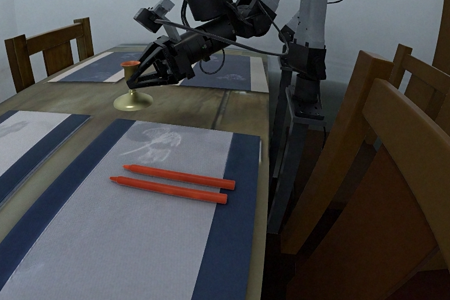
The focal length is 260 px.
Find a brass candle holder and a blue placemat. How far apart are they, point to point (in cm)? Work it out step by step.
Brass candle holder: pixel (136, 100), depth ≈ 41.6 cm
Blue placemat: pixel (110, 65), depth ≈ 92.5 cm
Offset across the image ≈ 34.5 cm
Depth offset = 92.5 - 41.6 = 50.9 cm
Distance = √(offset across the image² + depth offset²) = √(34.5² + 50.9²) = 61.5 cm
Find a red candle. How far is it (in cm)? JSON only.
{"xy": [201, 180], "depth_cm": 34.9}
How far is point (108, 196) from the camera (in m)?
0.33
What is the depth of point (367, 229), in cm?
27.8
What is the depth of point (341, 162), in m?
0.42
